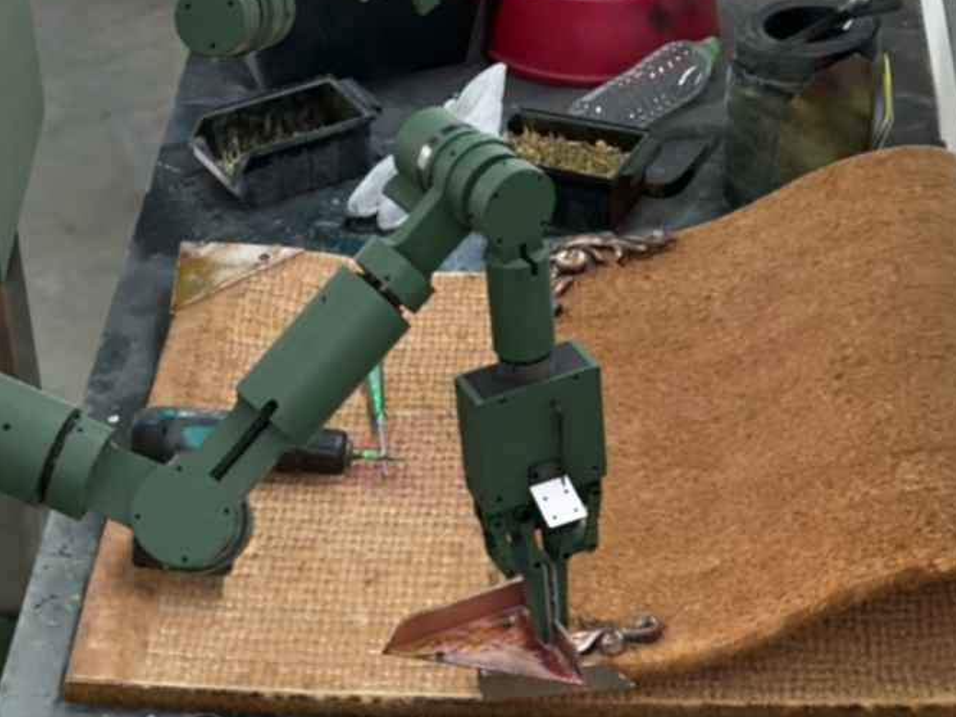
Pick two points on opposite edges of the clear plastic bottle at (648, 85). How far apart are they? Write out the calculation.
Real span: about 6.0 cm
Opposite edges: (636, 65), (666, 113)
Span in pixels = sqrt((666 - 636)^2 + (113 - 65)^2) = 57 px
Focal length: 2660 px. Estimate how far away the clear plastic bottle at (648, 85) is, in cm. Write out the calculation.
Depth = focal length * real span / span in pixels = 2660 * 6.0 / 57 = 280.0 cm
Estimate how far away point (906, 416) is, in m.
2.069
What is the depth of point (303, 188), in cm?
272.3
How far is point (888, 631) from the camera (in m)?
2.079
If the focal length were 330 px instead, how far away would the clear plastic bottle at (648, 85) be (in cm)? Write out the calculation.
Depth = focal length * real span / span in pixels = 330 * 6.0 / 57 = 34.7 cm
